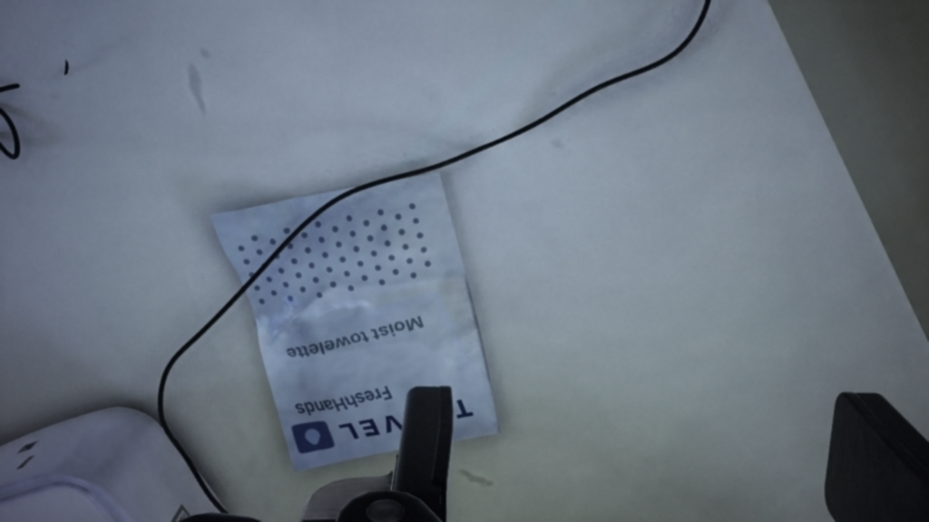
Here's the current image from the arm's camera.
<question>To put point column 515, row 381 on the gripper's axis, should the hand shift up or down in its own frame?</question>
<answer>down</answer>
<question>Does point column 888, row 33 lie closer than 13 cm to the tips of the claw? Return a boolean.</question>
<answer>false</answer>
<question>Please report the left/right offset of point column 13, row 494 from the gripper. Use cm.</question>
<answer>14 cm left</answer>
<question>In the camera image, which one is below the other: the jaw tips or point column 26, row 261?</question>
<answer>the jaw tips</answer>
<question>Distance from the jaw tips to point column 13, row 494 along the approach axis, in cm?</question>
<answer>5 cm</answer>
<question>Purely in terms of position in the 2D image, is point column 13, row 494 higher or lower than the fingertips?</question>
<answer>lower</answer>
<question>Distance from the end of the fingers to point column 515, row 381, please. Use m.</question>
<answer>0.10 m</answer>
